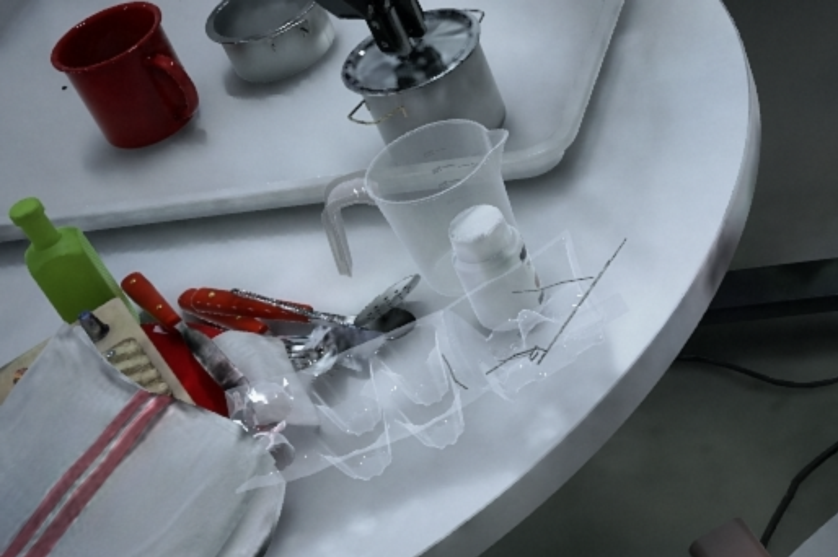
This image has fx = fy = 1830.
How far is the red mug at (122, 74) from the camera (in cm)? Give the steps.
True size ≈ 11.6 cm
Endpoints: (95, 13), (154, 144)
Size in the image = √((154 − 95)² + (144 − 13)²) = 144 px
Depth = focal length × true size / size in the image = 1830 × 11.6 / 144 = 147.4 cm
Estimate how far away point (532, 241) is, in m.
1.183
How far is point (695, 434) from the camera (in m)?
2.093
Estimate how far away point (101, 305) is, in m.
1.203
